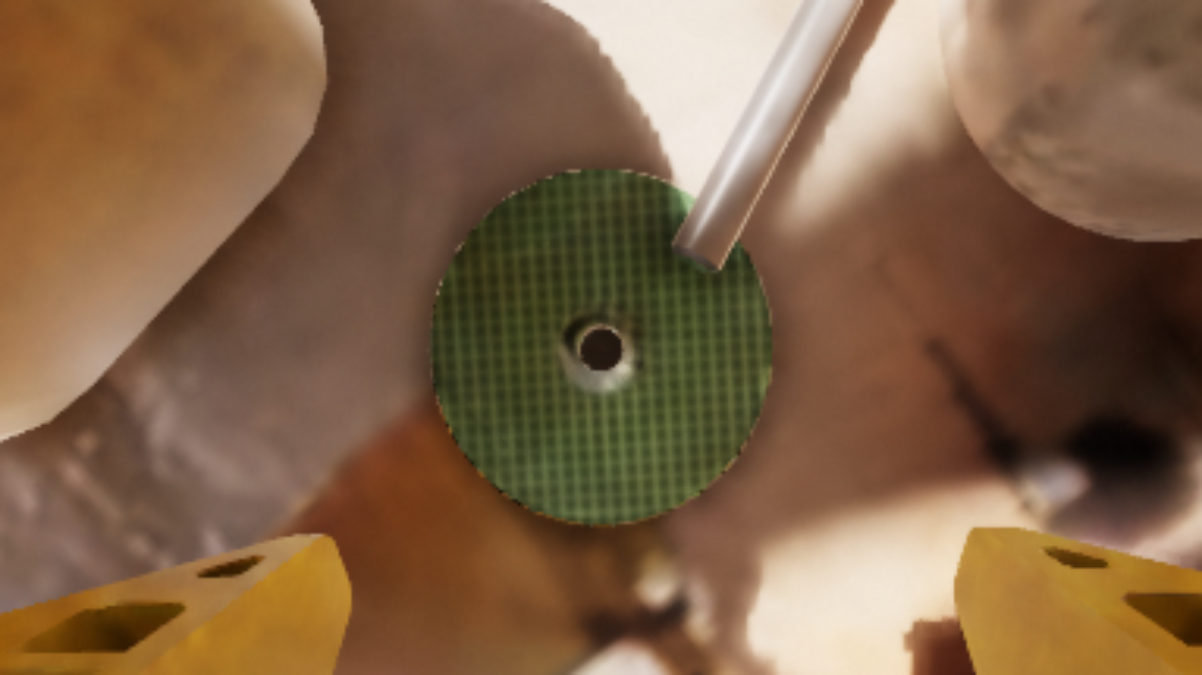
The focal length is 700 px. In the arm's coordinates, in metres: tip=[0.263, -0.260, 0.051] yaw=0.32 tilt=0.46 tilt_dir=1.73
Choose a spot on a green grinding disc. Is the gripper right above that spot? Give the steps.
Green grinding disc: pixel (676, 434)
Spot straight below the gripper: (626, 477)
Gap right in the picture ≈ 0.011 m
Gap up in the picture ≈ 0.009 m
Picture right, in the arm's axes = (cos(yaw), sin(yaw)) = (cos(0.32), sin(0.32)) = (0.949, 0.315)
Picture up, in the arm's axes = (-sin(yaw), cos(yaw)) = (-0.315, 0.949)
Move = gap right × picture right + gap up × picture up = 0.011 × (0.949, 0.315) + 0.009 × (-0.315, 0.949) = (0.008, 0.012) m
New position = tip + move = (0.263, -0.260) + (0.008, 0.012) = (0.271, -0.248) m
Distance to move = √(0.008² + 0.012²) = 0.014 m
Lined up (within 0.02 m)? 0.014 < 0.02, so yes
